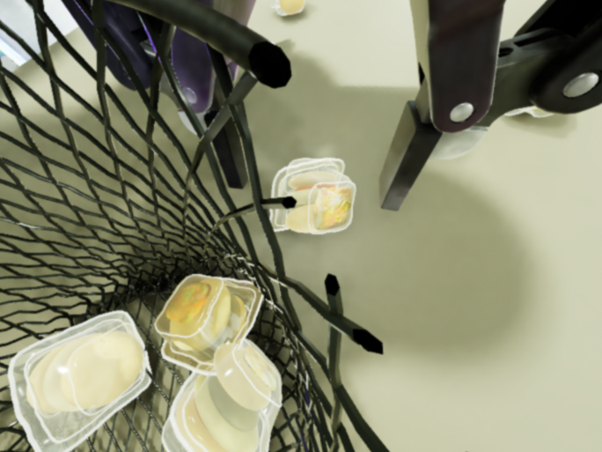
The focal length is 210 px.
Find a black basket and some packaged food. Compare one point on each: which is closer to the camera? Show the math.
Black basket: at (213, 28), depth ≈ 1.6 cm
Packaged food: at (248, 393), depth ≈ 6.5 cm
Compare the depths: 1.6 < 6.5
Closer: black basket
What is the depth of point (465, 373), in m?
0.09
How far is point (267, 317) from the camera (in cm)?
10.6
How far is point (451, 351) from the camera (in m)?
0.09
